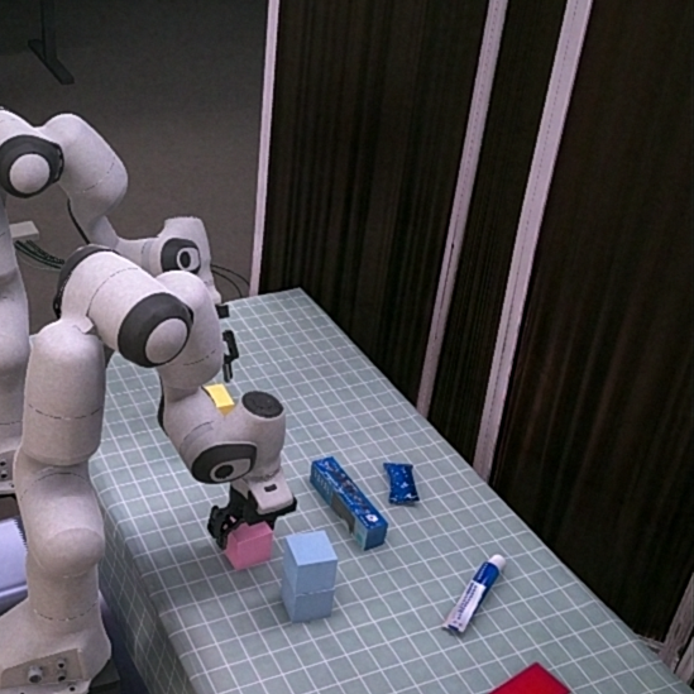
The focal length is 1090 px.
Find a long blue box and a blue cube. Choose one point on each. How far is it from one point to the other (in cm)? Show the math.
Long blue box: at (349, 505), depth ≈ 204.1 cm
Blue cube: at (300, 551), depth ≈ 181.7 cm
Gap in the image plane ≈ 12.1 cm
Depth gap = 204.1 - 181.7 = 22.4 cm
Total distance = √(gap in the image plane² + depth gap²) = √(12.1² + 22.4²) = 25.5 cm
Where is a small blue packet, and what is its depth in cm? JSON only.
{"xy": [407, 487], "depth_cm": 212.6}
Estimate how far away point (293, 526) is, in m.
2.067
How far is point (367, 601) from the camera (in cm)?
192.0
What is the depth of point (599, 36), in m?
1.870
